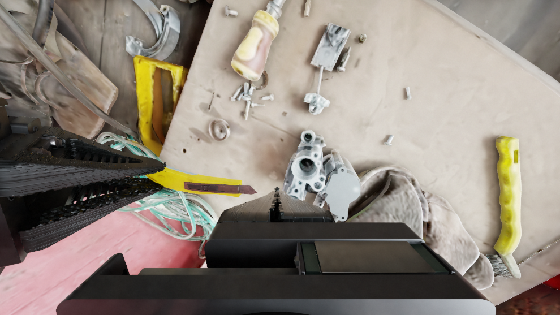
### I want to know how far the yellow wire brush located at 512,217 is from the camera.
Somewhere near 0.174 m.

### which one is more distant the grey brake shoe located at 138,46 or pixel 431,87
The more distant is the grey brake shoe located at 138,46.

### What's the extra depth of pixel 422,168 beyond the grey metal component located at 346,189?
The gap is 0.035 m.

